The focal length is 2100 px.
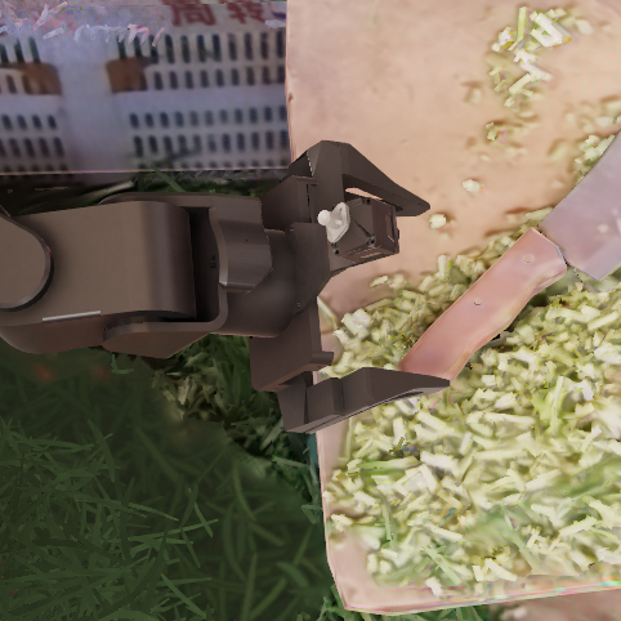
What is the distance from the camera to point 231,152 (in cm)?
161.4

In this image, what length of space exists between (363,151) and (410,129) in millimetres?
32

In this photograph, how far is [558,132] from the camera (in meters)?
1.266

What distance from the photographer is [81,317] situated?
1.036 metres

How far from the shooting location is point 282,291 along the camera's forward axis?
107.9 cm

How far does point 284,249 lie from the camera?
108.5cm

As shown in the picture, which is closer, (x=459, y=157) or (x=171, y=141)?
(x=459, y=157)

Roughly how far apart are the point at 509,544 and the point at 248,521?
412 millimetres

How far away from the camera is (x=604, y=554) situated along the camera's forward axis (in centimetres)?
115.8

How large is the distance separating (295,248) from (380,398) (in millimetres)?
89

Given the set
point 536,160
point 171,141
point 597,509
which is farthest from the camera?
point 171,141

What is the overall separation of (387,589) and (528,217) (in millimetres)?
239

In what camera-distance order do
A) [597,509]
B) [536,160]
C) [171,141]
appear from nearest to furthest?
[597,509], [536,160], [171,141]

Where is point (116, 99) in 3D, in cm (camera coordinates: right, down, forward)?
(-14.1, -15.4, 152.8)

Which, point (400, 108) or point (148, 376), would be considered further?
point (148, 376)

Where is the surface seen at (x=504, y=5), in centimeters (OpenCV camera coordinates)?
(12.0, -18.9, 129.8)

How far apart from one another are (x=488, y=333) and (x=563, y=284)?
2.75 inches

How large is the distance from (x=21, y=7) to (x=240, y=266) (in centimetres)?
41.8

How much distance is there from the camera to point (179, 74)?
4.908 ft

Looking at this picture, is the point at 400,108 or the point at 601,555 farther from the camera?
the point at 400,108

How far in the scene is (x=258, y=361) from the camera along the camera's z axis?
1.117 meters

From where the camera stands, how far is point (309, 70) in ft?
4.219

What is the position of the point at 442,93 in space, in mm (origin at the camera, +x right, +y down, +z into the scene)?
(80, -132, 1277)
